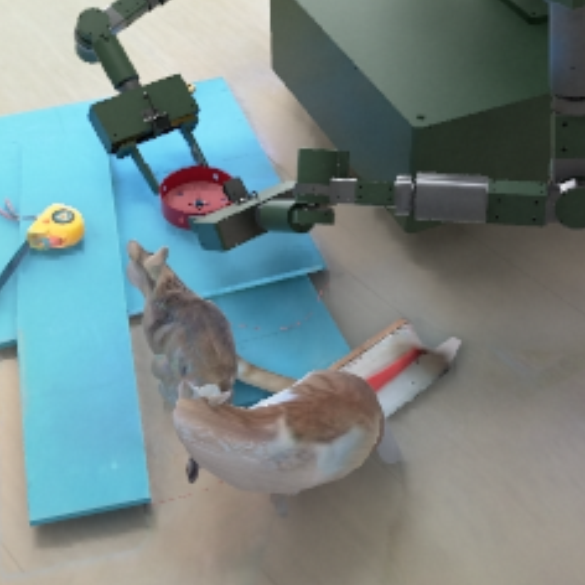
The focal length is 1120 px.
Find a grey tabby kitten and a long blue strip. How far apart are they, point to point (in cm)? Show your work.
Grey tabby kitten: at (174, 311), depth ≈ 140.2 cm
Long blue strip: at (100, 444), depth ≈ 133.8 cm
Offset across the image ≈ 17.3 cm
Depth offset = 140.2 - 133.8 = 6.4 cm
Total distance = √(offset across the image² + depth offset²) = √(17.3² + 6.4²) = 18.4 cm
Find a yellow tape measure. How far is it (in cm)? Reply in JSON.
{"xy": [63, 226], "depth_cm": 159.4}
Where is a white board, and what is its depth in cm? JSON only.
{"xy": [405, 353], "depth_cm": 150.0}
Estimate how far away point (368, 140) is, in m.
1.667
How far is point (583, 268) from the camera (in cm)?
167.0
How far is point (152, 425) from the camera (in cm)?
140.3
